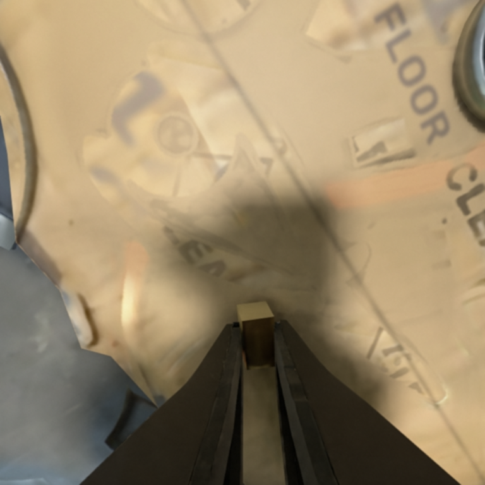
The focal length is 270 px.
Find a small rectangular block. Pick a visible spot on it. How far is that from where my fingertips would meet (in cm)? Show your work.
Where the fingertips would meet: at (257, 336), depth: about 9.7 cm
Small rectangular block: at (261, 341), depth: about 8.9 cm
Ahead = object depth - fingertip depth = 8.9 - 9.7 = -0.8 cm
Right of the fingertips: about 0.1 cm
Down from the fingertips: about -0.1 cm
Distance = sqrt(ahead^2 + right^2 + down^2) = sqrt((-0.8)^2 + 0.1^2 + (-0.1)^2) = 0.8 cm
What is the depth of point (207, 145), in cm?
8.9
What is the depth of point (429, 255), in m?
0.098
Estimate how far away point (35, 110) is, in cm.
8.7
